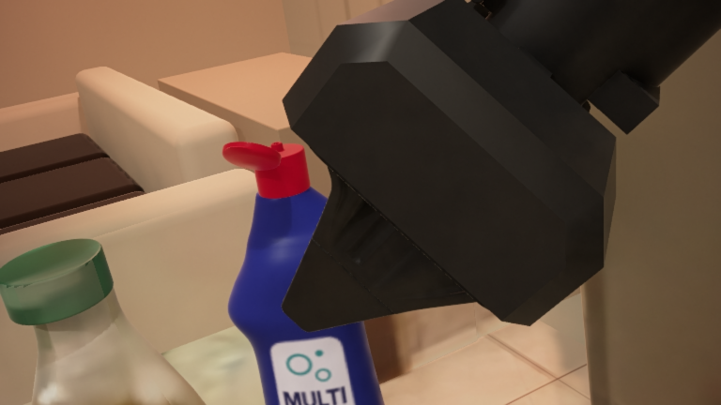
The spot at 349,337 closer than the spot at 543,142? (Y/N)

N

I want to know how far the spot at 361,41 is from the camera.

Judging by eye, the spot at 361,41 is 12.4 centimeters from the camera.

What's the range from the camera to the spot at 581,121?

From where the picture was taken, the spot at 581,121 is about 14.3 centimeters away.

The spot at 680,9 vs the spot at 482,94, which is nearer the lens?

Checking the spot at 680,9 against the spot at 482,94, the one with less depth is the spot at 482,94.

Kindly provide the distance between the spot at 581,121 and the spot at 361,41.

The distance separating the spot at 581,121 and the spot at 361,41 is roughly 4.8 centimeters.

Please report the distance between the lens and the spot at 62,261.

Relative to the camera, the spot at 62,261 sits at a depth of 22.5 centimeters.

